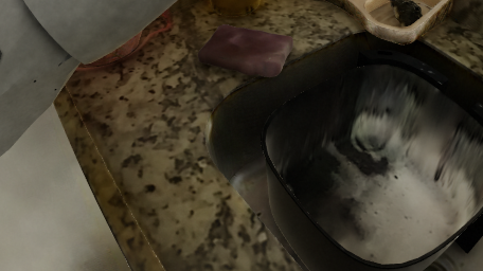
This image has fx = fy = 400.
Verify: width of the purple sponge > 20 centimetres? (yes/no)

no

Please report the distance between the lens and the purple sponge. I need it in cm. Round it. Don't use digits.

forty-four centimetres

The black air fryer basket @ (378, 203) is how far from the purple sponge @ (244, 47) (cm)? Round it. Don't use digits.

twenty-six centimetres

